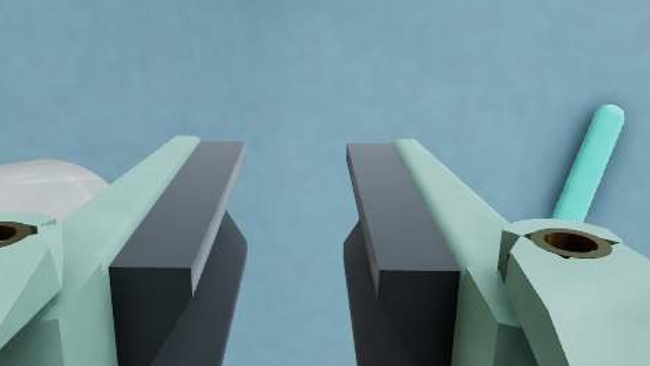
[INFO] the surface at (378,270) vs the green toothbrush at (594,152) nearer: the surface at (378,270)
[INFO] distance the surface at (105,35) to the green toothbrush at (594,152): 0.192 m
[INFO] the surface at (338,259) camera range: 0.242 m
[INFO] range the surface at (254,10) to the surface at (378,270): 0.193 m
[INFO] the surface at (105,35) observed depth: 0.234 m
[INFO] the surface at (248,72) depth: 0.234 m
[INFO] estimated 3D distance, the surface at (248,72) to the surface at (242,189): 0.046 m
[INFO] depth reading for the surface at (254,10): 0.232 m
